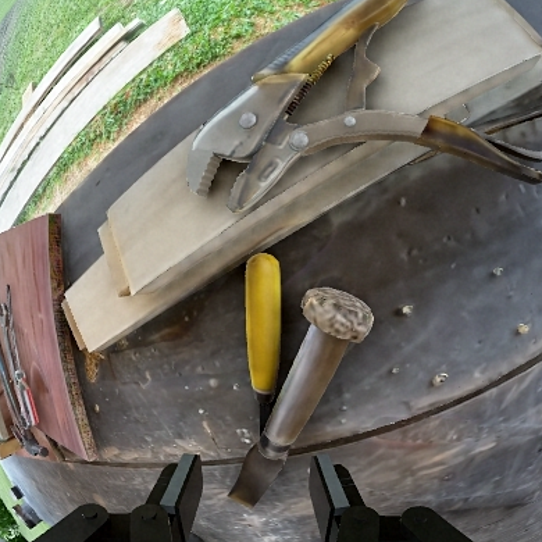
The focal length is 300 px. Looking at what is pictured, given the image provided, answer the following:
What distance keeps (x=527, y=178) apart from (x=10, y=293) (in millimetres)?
595

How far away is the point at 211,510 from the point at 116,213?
0.36 m

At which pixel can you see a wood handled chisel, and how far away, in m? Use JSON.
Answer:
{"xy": [317, 370], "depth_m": 0.187}

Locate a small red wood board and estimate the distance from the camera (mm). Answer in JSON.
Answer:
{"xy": [39, 345], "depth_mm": 312}

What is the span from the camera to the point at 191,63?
111.9 centimetres

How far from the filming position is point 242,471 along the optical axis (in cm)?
23.9

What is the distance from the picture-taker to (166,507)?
0.231 ft

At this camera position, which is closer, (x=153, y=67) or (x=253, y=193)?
(x=253, y=193)

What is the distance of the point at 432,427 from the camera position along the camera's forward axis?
200 mm

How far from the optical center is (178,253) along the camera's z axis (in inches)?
7.94

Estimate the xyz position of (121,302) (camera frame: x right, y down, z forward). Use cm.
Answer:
(-14.3, 3.0, 25.9)

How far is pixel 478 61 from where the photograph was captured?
126mm

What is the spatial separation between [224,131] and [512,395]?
0.30 metres

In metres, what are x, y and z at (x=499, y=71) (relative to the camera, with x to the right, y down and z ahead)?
(0.152, -0.130, 0.122)

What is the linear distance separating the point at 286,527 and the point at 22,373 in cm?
43.2

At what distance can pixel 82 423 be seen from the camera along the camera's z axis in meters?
0.31

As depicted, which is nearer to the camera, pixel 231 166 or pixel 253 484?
pixel 231 166

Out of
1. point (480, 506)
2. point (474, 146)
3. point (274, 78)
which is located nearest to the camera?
point (474, 146)

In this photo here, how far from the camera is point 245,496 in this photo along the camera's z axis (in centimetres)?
24.6
